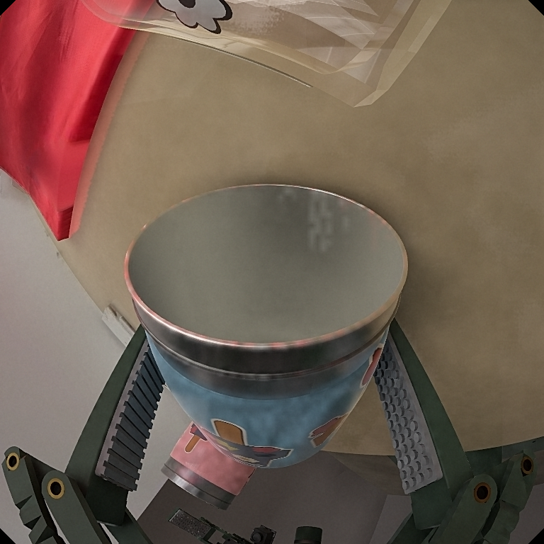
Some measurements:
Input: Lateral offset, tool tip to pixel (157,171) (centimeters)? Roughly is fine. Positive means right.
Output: -7
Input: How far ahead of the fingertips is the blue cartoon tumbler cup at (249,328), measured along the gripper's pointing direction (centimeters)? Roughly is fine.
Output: 2
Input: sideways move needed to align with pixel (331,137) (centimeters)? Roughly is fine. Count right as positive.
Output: 2
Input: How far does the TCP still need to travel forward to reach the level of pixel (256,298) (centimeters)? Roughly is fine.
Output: 2
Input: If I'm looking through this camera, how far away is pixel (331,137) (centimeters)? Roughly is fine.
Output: 8
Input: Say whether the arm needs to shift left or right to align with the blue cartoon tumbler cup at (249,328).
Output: left
